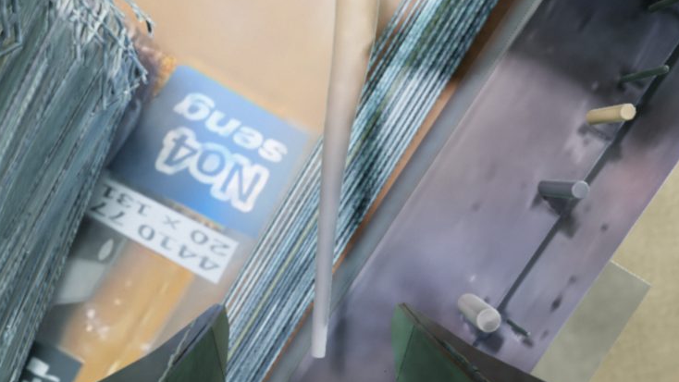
Query: At what distance from the camera does the surface at column 334, row 47 appear?
A: 10.0 in
B: 6.1 in
Result: B
Query: When you look at this picture and think about how far things are from the camera, which would you say is nearer, the surface at column 367, row 296 or the surface at column 120, row 301?
A: the surface at column 120, row 301
B: the surface at column 367, row 296
Result: B
Query: What is the range offset of the surface at column 299, row 134 behind the surface at column 418, row 363?
A: 4.1 in
B: 7.4 in
Result: B
Query: Estimate depth: the surface at column 257, row 232.
A: 17.1 in
B: 11.4 in
C: 7.6 in
Result: B
